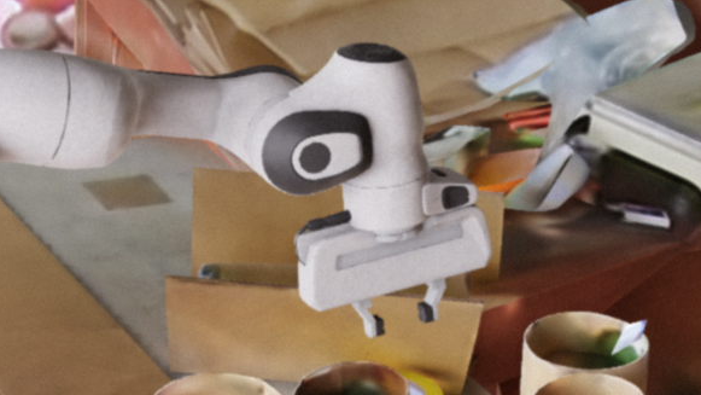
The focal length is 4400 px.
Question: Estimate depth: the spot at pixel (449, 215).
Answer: about 4.4 meters

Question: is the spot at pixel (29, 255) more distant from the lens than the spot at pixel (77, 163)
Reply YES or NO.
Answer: YES

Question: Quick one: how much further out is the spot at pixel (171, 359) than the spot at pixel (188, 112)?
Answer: about 0.8 meters

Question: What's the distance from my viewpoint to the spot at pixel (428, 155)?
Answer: about 5.5 meters

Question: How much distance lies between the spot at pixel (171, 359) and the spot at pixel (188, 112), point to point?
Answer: about 0.8 meters

